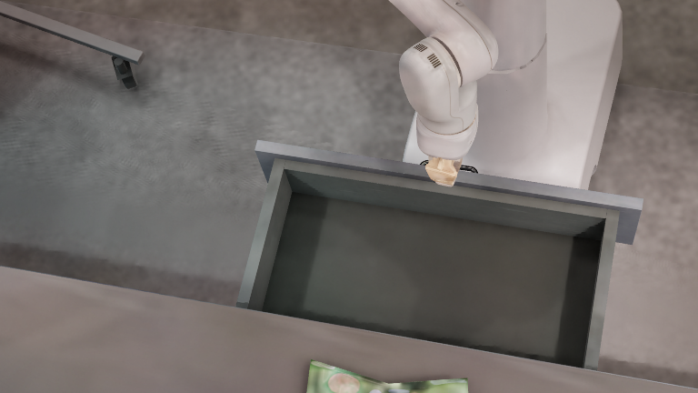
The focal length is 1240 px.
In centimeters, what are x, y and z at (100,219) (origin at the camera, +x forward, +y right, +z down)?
(272.6, -54.8, 5.1)

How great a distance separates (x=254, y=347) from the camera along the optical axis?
1653 mm

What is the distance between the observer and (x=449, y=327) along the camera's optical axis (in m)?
1.878

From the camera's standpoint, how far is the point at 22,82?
113.94 inches

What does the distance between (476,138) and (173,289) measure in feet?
2.559

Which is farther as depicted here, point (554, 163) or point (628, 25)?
point (628, 25)

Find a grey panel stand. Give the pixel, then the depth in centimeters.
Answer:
(35, 20), 277.6 centimeters

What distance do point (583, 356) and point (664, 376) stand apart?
2.242 feet

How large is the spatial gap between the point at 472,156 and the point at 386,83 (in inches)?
20.06

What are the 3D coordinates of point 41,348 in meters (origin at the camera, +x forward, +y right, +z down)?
(1.685, -0.419, 0.207)

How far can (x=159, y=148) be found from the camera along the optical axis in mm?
2783

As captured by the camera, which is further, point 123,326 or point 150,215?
point 150,215

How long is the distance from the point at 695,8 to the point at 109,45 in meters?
1.312

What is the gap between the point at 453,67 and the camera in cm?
154.1

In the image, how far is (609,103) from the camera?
256.7cm

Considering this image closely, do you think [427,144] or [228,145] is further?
[228,145]

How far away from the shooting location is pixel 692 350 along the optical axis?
2.466m

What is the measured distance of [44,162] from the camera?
2800mm
